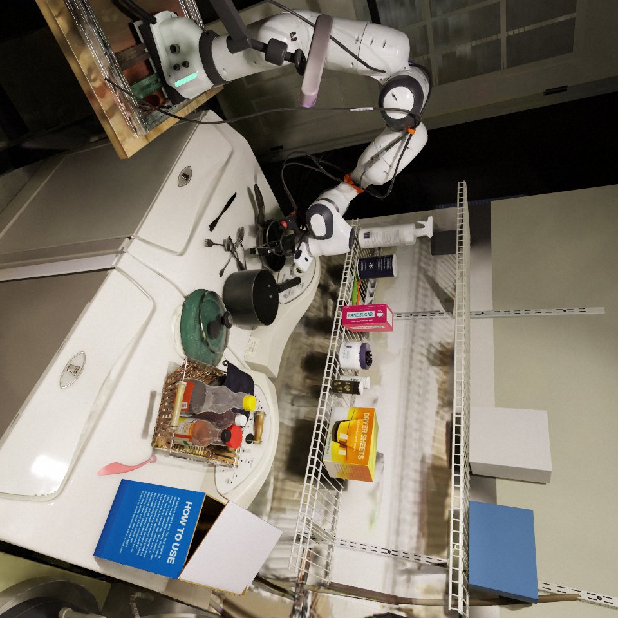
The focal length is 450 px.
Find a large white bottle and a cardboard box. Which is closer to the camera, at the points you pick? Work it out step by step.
Large white bottle: at (369, 234), depth ~ 172.3 cm
Cardboard box: at (229, 555), depth ~ 96.4 cm
Compare the depths: 96.4 < 172.3
Closer to the camera: cardboard box
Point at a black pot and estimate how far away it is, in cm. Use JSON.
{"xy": [251, 293], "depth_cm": 138.6}
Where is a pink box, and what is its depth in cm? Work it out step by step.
Location: (383, 318)
Opposite edges: (341, 318), (393, 317)
Span in pixels = sqrt((393 - 341)**2 + (318 - 317)**2) = 52 px
Actual span ~ 18.0 cm
Distance = focal length * actual span / span in pixels = 450 * 18.0 / 52 = 155.8 cm
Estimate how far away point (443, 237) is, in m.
1.933
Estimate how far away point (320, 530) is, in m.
1.333
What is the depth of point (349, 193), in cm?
138.2
